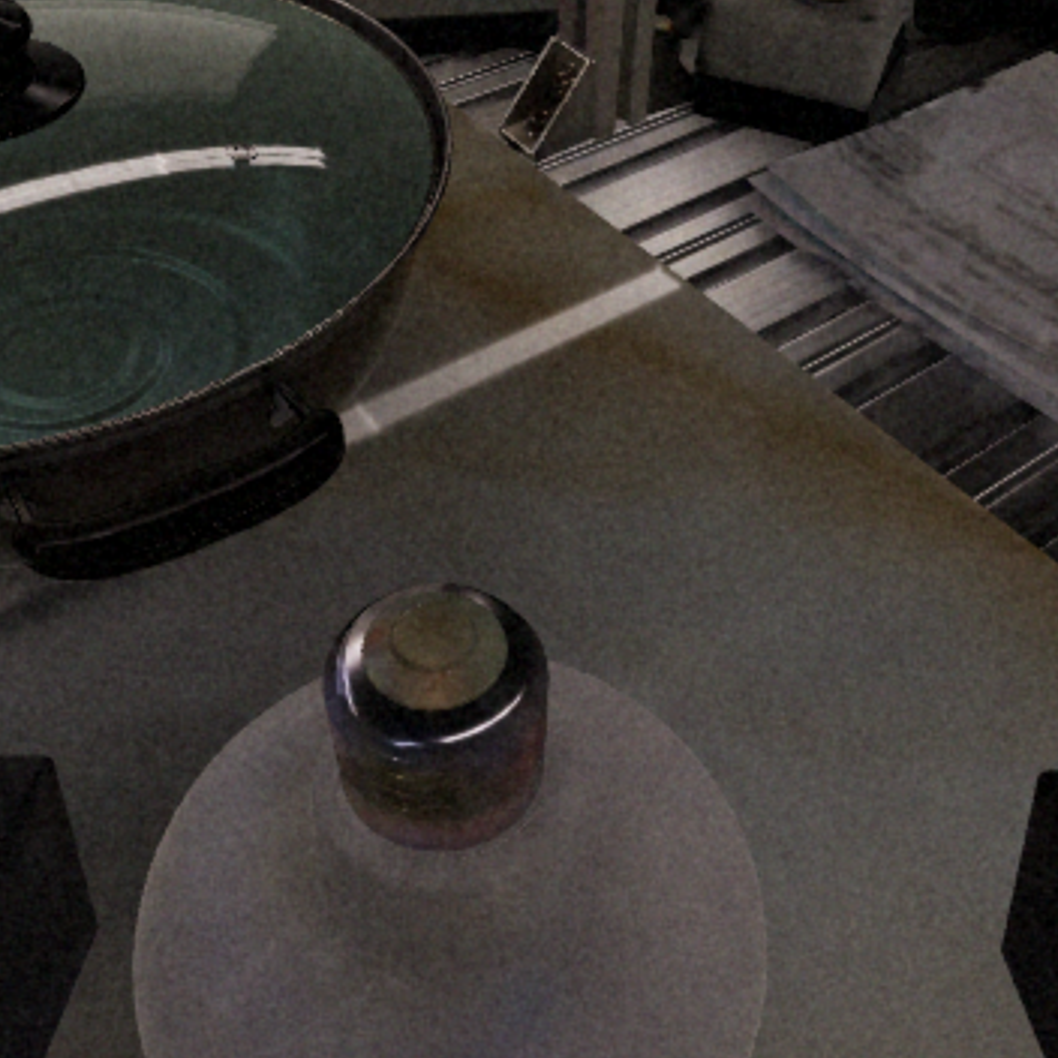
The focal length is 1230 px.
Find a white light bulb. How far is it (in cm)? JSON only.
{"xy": [521, 924], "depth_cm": 15.8}
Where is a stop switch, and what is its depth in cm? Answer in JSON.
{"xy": [804, 67], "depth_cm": 52.0}
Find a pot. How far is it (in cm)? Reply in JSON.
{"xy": [305, 440], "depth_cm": 29.4}
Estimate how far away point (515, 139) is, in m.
0.530
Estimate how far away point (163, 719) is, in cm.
33.8
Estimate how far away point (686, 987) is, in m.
0.168
